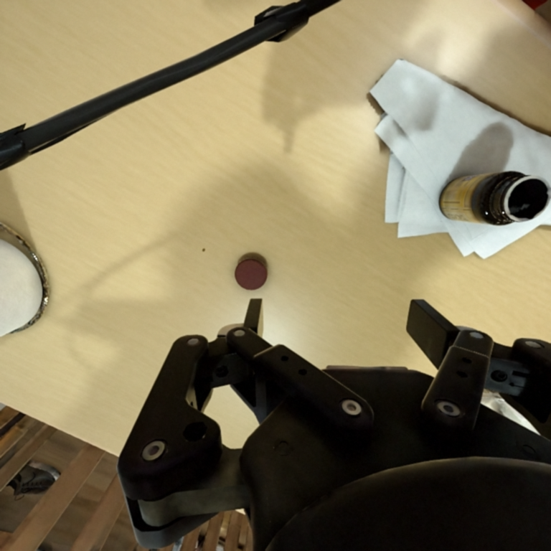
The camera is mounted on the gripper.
Could you check which is nearer to the camera, the dark pill bottle at (458,202) or the dark red bottle cap? Format: JSON Answer: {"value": "dark pill bottle"}
What's the actual width across the dark red bottle cap? [mm] Format: JSON Answer: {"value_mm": 40}
